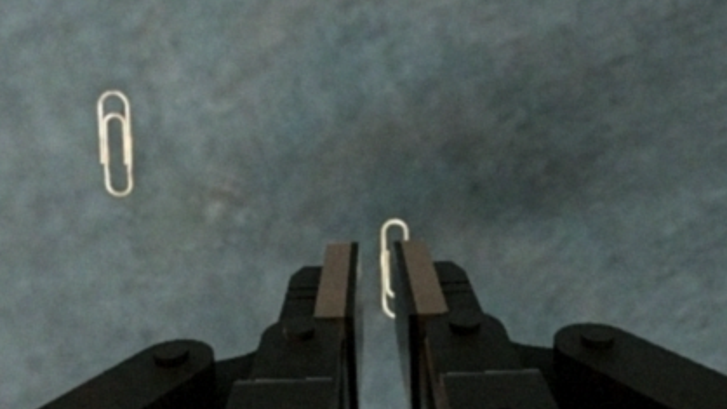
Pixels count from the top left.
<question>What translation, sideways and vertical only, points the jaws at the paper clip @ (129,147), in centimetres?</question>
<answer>Left: 6.4 centimeters, then up: 2.1 centimeters.</answer>
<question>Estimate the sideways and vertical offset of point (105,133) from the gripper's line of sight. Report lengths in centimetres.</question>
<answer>Left: 7.0 centimeters, then up: 2.4 centimeters.</answer>
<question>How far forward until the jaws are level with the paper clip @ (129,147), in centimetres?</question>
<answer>4.7 centimeters.</answer>
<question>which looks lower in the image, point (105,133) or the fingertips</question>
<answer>The fingertips.</answer>
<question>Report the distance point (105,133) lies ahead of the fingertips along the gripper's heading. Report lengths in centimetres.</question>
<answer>4.7 centimeters.</answer>
